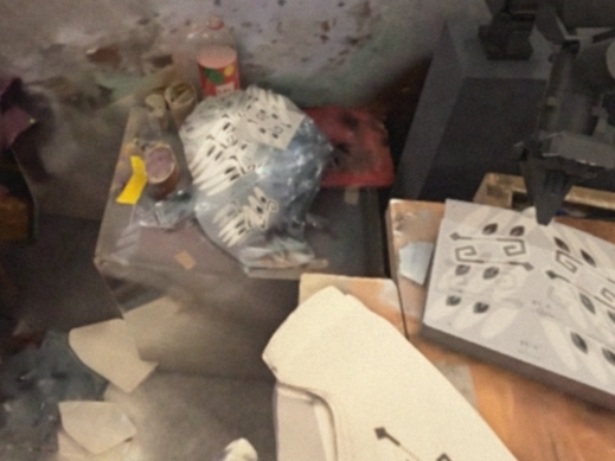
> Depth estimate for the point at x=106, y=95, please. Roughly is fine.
~129 centimeters
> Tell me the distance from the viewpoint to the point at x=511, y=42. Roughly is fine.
~85 centimeters
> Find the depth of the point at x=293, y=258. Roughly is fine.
~112 centimeters
